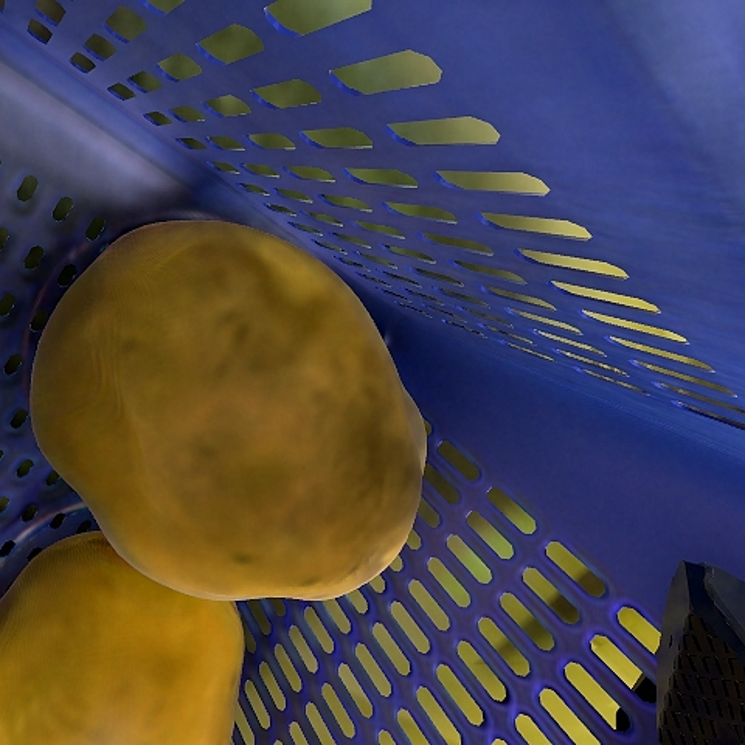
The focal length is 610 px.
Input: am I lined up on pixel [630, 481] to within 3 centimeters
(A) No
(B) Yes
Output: A
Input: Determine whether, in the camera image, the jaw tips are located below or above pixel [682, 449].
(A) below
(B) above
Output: A
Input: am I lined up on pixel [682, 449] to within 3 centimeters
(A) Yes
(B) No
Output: B
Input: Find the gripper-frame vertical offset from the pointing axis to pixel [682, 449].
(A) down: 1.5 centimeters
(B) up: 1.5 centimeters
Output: B
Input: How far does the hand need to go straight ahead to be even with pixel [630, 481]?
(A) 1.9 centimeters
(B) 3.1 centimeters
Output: A
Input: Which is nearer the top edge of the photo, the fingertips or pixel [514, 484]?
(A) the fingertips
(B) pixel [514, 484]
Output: B
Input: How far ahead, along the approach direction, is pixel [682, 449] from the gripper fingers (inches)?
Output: 0.4 inches.
